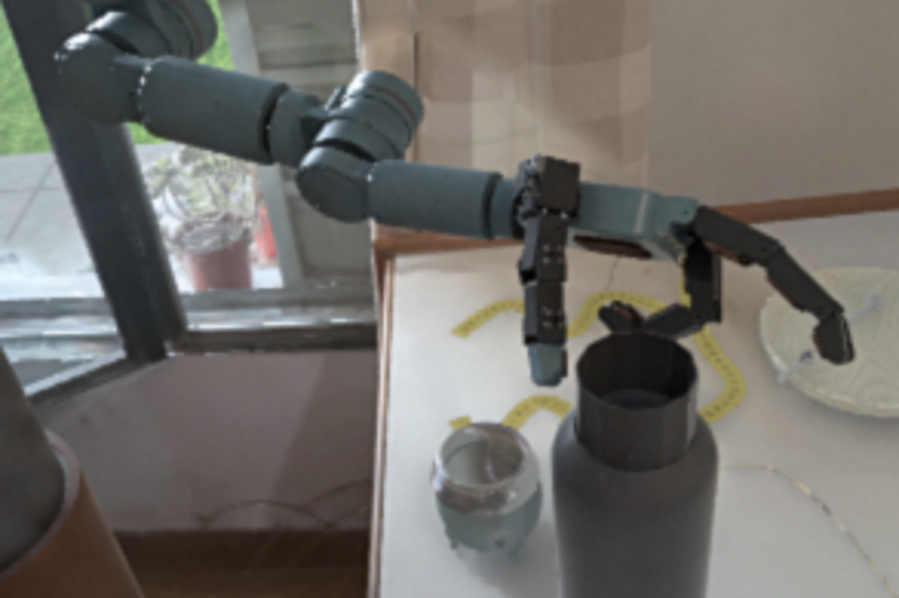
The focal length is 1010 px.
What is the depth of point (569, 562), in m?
0.59
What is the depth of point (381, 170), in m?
0.71
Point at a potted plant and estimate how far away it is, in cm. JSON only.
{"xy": [216, 234], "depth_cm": 138.6}
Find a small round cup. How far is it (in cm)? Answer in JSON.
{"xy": [470, 464], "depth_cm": 75.2}
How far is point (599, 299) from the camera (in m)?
0.98
